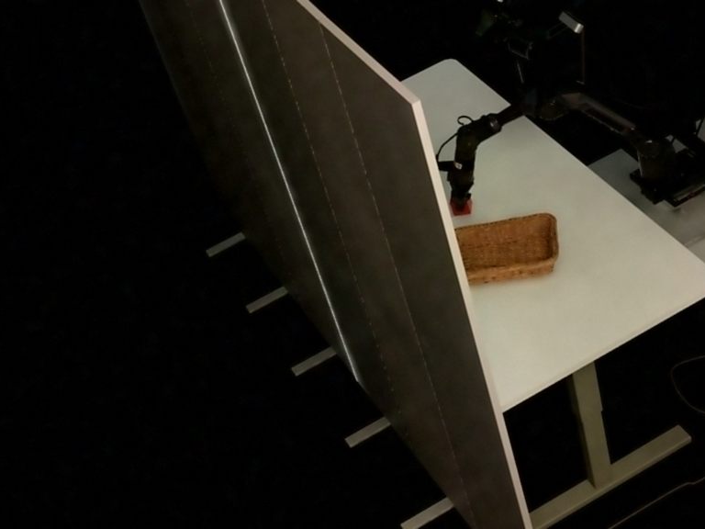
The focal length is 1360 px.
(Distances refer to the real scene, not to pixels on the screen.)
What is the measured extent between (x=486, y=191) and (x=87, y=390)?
1.733m

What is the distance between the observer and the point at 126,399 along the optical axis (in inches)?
185.50

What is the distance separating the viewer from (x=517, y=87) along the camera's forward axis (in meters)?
4.097

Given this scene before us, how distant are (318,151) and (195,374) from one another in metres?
1.577

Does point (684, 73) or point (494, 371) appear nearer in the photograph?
point (494, 371)

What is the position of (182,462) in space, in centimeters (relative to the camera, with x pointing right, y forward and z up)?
(-55.1, 442.3, -64.1)

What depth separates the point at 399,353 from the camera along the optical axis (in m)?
3.641

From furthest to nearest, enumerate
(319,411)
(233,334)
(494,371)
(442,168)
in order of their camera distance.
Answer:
1. (233,334)
2. (319,411)
3. (442,168)
4. (494,371)

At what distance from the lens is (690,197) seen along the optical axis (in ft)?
13.256

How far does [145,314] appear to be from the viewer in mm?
5023

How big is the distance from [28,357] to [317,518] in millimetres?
1462

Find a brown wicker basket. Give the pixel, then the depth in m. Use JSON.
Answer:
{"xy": [543, 263], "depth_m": 3.483}

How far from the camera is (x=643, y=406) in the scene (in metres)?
4.114

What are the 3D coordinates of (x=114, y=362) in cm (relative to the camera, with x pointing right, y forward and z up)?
(-84.8, 486.9, -34.8)

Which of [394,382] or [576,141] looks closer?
[394,382]

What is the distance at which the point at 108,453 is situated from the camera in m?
4.538

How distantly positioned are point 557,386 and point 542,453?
10.64 inches

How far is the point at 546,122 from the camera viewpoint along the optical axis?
5283mm
